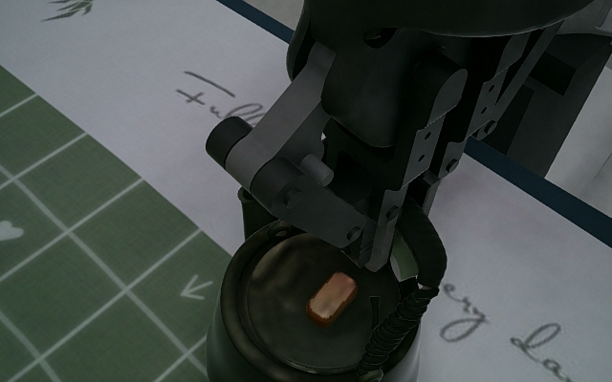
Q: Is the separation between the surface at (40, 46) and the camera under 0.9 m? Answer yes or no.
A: Yes.
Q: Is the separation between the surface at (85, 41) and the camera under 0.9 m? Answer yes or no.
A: Yes.
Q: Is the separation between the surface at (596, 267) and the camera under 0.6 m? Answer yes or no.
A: Yes.
